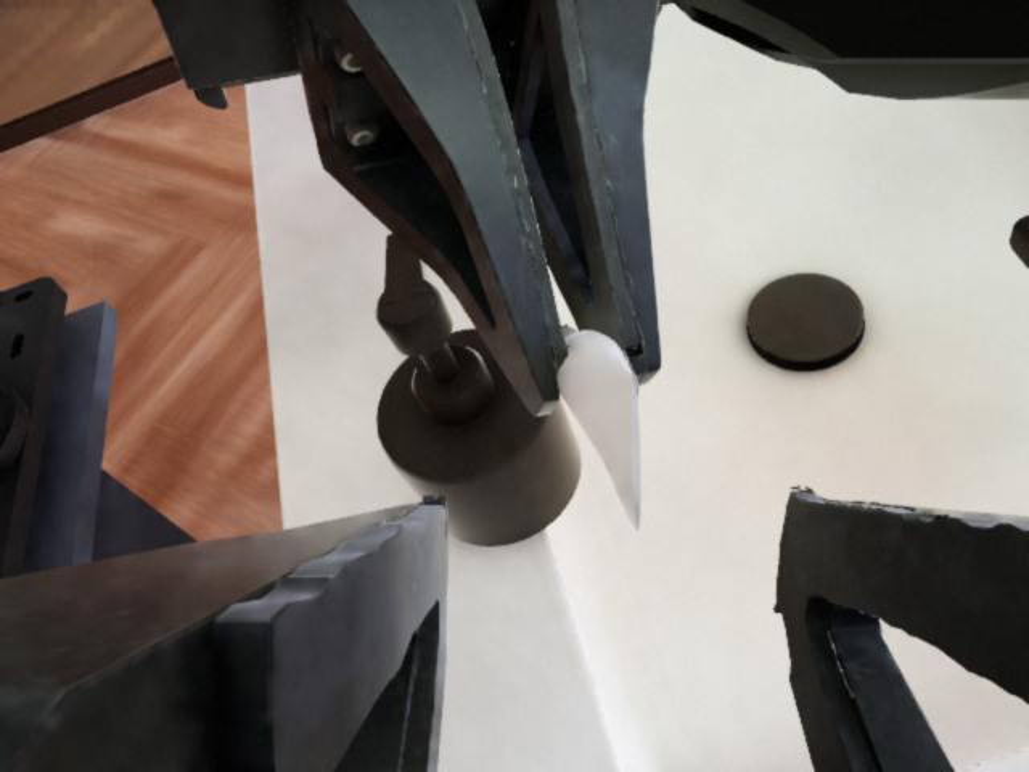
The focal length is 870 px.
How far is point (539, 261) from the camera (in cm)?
12.5
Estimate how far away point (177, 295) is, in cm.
176.5
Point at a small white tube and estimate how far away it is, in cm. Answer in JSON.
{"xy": [606, 410], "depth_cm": 10.3}
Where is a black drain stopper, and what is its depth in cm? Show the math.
Pixel: (835, 309)
Endpoints: (748, 317), (863, 317)
Size in the image = 863 - 748 = 115 px
Physical size ≈ 6.5 cm
Depth = focal length * physical size / size in the image = 870 * 6.5 / 115 = 49.2 cm
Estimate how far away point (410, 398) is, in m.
0.32
